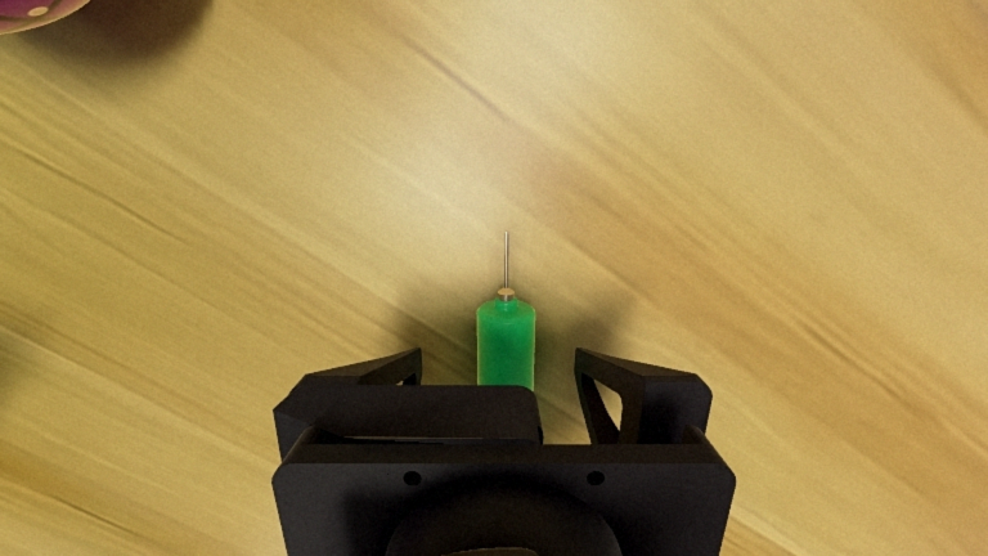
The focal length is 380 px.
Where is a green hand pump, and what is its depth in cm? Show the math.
Position in the image: (499, 345)
Opposite edges: (477, 310), (534, 310)
Apparent span = 534 - 477 = 57 px
Physical span ≈ 2.8 cm
Depth = focal length × physical span / apparent span = 380 × 2.8 / 57 = 18.7 cm
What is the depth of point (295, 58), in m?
0.168
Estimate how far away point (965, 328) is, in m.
0.205
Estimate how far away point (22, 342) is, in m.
0.213
